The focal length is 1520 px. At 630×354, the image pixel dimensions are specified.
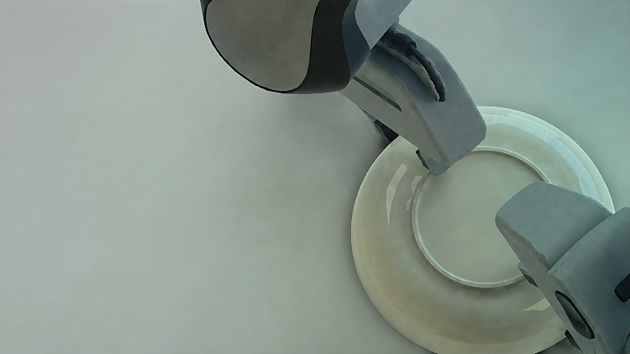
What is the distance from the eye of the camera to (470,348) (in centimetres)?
99.6

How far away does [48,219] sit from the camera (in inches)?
41.90

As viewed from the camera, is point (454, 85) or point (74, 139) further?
point (74, 139)

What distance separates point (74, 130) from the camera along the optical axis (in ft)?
3.559

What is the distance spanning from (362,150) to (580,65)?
0.165m

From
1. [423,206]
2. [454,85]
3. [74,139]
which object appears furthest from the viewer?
[74,139]

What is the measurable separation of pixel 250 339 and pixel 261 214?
8.9cm

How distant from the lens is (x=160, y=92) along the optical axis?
1.090 metres

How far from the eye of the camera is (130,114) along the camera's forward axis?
1.086 meters

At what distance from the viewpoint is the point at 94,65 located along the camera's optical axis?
1.100m

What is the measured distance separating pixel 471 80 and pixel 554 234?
9.33 inches

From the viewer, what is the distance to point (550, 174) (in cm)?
101.5

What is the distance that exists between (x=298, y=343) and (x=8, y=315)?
20.0cm

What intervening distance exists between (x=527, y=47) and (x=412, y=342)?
0.230m

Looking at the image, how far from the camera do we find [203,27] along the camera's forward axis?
1104 millimetres

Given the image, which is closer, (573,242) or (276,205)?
(573,242)

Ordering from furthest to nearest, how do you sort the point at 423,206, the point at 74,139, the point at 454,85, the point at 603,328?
the point at 74,139 > the point at 423,206 > the point at 454,85 > the point at 603,328

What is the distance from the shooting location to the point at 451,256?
3.281 ft

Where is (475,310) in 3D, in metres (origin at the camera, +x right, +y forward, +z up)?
(0.104, 0.988, -0.087)

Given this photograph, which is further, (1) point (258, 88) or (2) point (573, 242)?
(1) point (258, 88)

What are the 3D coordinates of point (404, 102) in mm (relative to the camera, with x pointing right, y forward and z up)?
(53, 909, 45)

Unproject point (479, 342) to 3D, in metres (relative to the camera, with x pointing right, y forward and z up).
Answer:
(0.107, 0.992, -0.108)

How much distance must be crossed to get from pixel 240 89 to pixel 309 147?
2.63 inches
